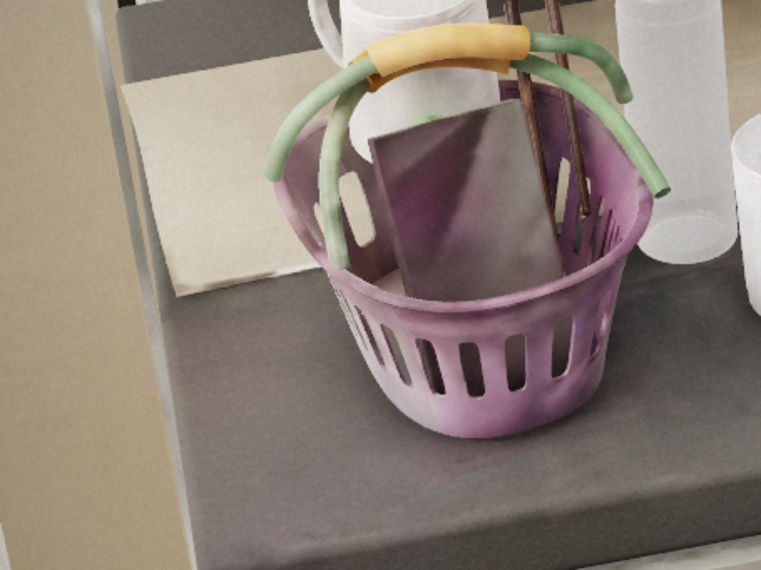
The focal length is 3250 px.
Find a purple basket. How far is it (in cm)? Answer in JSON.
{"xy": [609, 166], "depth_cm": 151.2}
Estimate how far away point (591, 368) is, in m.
1.470
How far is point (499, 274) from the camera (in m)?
1.473
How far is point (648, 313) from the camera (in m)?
1.542
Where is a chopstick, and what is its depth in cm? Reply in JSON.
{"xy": [579, 178], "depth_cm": 152.3}
